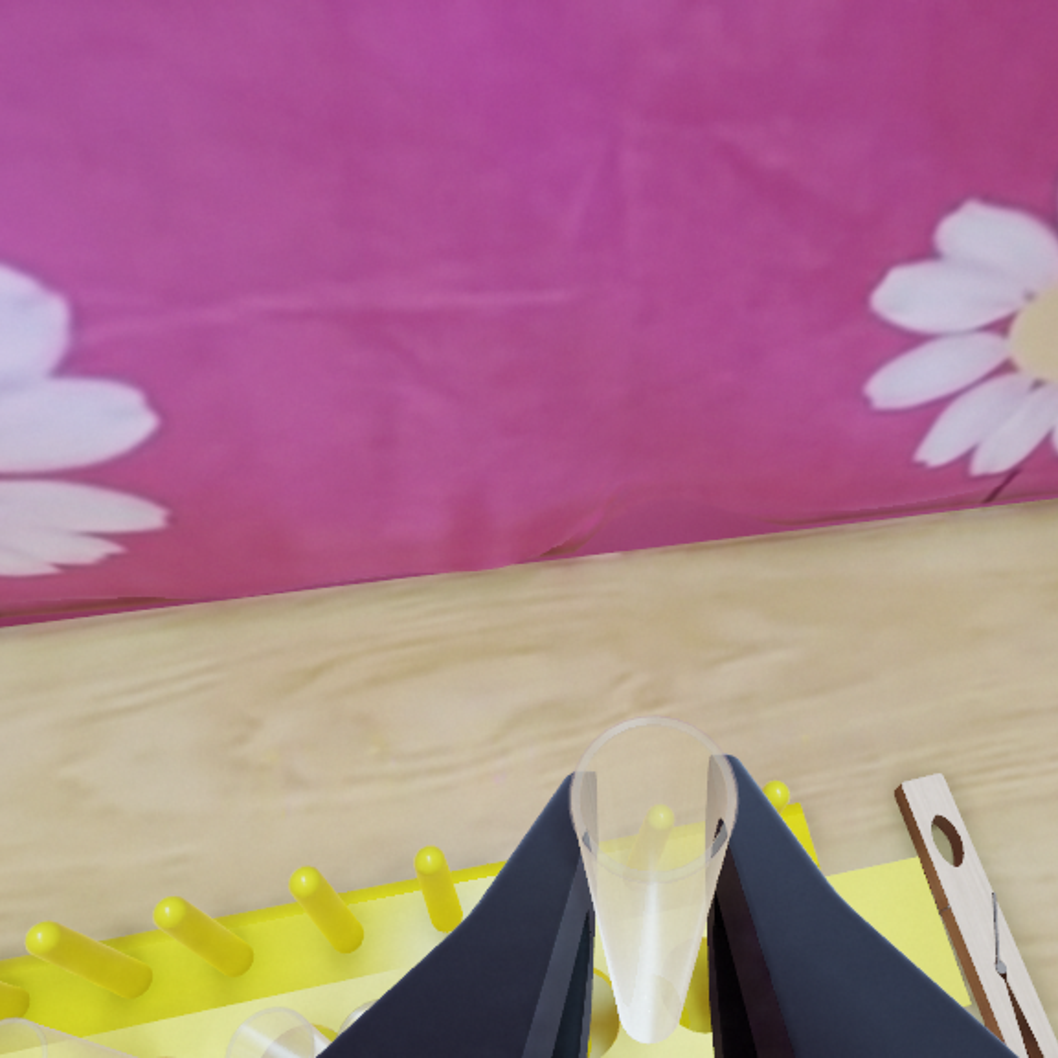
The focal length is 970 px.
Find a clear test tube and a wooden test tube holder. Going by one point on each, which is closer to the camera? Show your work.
Clear test tube: at (632, 794), depth ≈ 9.9 cm
Wooden test tube holder: at (1014, 1014), depth ≈ 32.1 cm
Comparison: 9.9 < 32.1
Answer: clear test tube
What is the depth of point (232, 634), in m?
0.377
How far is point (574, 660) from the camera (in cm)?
38.7
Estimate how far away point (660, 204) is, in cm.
26.9
